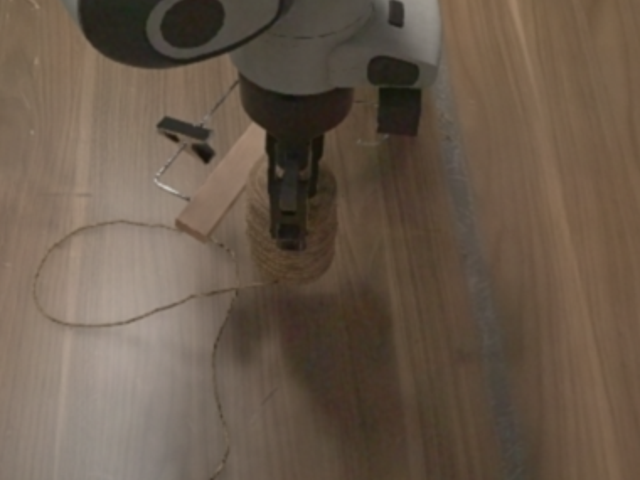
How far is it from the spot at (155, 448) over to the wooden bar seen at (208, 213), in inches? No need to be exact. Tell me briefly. Around 8 in.
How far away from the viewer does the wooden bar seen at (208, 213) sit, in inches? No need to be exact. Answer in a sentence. It's roughly 30 in from the lens.
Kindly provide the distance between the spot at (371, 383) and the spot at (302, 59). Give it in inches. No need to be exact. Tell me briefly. Best guess: 13 in.
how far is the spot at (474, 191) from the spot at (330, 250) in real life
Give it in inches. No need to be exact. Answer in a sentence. I get 9 in.
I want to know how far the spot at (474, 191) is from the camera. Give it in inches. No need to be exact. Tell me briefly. Maybe 37 in.
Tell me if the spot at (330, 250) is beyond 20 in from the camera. Yep.
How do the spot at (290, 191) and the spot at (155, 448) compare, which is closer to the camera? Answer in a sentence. It looks like the spot at (290, 191) is nearer.
